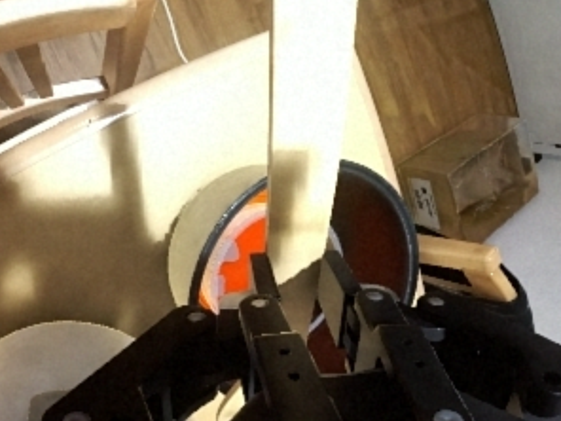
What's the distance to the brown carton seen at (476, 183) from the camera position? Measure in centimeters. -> 152.1 centimetres
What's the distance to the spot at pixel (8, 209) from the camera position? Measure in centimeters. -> 38.2 centimetres
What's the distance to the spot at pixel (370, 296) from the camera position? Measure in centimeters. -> 12.9 centimetres
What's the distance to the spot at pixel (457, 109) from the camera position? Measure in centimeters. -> 172.5 centimetres
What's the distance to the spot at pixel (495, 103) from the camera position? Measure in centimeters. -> 184.2 centimetres
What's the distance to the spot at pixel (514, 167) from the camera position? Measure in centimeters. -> 172.1 centimetres
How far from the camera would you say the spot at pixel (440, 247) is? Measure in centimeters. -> 65.2 centimetres
